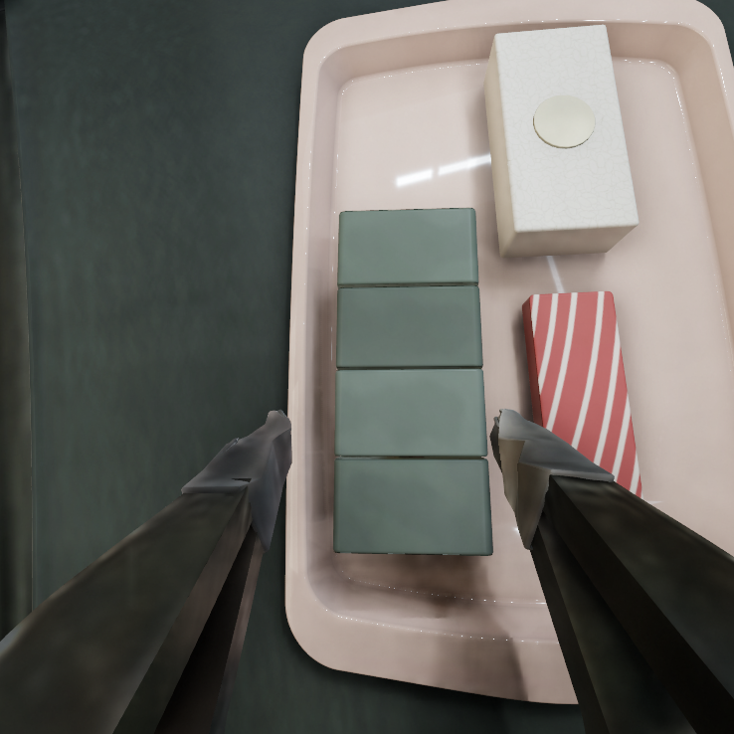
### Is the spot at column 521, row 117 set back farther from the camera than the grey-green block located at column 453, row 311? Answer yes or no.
Yes.

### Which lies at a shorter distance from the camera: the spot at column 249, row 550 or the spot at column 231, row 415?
The spot at column 249, row 550 is in front.

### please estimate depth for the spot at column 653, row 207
Approximately 6.0 inches.

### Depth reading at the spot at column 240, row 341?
The depth is 6.3 inches.

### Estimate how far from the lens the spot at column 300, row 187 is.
Looks like 6.0 inches.

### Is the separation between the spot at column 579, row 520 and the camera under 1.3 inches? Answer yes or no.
No.

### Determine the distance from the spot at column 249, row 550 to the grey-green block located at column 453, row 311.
2.8 inches or so.

